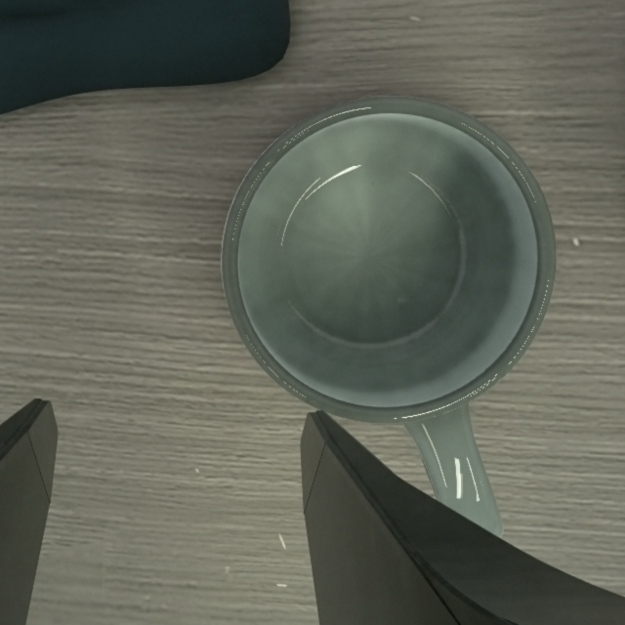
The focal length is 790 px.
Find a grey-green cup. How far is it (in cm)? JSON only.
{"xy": [456, 239], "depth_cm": 26.5}
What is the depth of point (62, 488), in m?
0.311
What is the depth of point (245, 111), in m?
0.287
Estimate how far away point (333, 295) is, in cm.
27.3
